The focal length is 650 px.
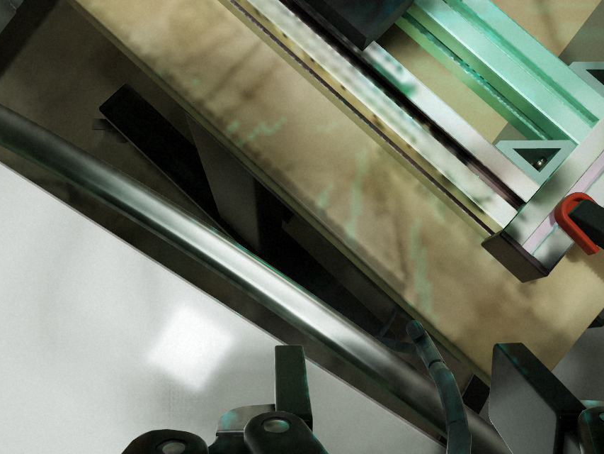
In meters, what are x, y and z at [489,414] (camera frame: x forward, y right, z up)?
(0.167, 0.048, -0.048)

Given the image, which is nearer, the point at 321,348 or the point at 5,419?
the point at 5,419

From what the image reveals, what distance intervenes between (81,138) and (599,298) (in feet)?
3.205

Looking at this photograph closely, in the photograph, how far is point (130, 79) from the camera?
1.206m

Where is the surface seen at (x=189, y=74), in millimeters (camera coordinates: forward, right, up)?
(448, -78, 105)

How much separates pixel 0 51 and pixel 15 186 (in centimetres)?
112.3

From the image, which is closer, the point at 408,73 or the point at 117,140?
the point at 408,73

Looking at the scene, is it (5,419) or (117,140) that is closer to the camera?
(5,419)

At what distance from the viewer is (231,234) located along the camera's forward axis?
1026 mm

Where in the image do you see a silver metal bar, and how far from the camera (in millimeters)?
(238, 258), 325 millimeters

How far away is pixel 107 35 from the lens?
0.466 m

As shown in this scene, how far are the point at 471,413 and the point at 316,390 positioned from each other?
129 millimetres

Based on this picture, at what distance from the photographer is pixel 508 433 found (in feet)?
0.506

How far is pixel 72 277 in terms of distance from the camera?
0.223m

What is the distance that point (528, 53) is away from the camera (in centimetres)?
42.4

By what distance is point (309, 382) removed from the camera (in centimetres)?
22.0

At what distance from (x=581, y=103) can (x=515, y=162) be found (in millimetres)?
60

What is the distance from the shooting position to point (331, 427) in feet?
0.714
